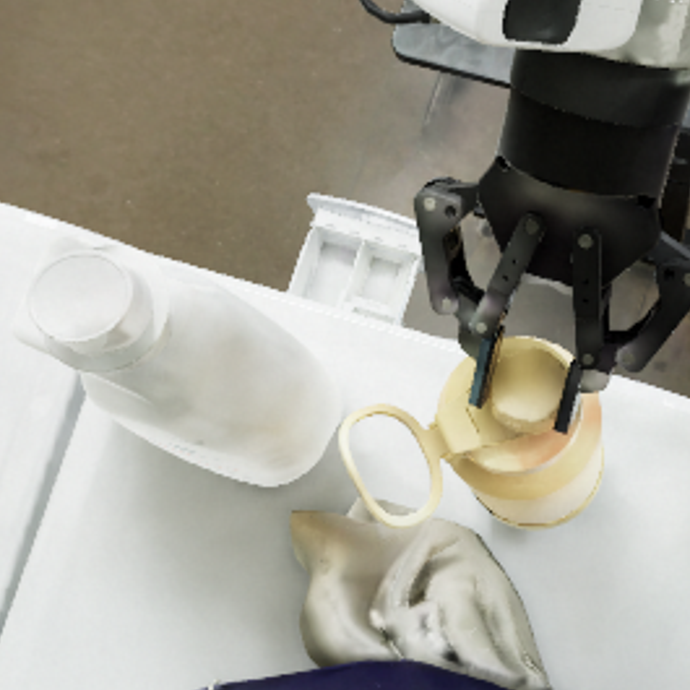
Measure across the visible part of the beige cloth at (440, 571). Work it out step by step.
Real size ≈ 10.2 cm
Endpoints: (424, 661), (450, 520)
Size in the image = sqrt((450 - 424)^2 + (661 - 520)^2) = 143 px
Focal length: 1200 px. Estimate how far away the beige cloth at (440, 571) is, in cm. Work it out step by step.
Distance from the camera = focal length * real size / size in the image = 1200 * 10.2 / 143 = 85.6 cm
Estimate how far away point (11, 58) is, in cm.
219.7
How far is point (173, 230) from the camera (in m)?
2.13
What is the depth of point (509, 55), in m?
1.31
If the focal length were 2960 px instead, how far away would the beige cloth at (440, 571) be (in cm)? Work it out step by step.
Distance from the camera = focal length * real size / size in the image = 2960 * 10.2 / 143 = 211.1 cm
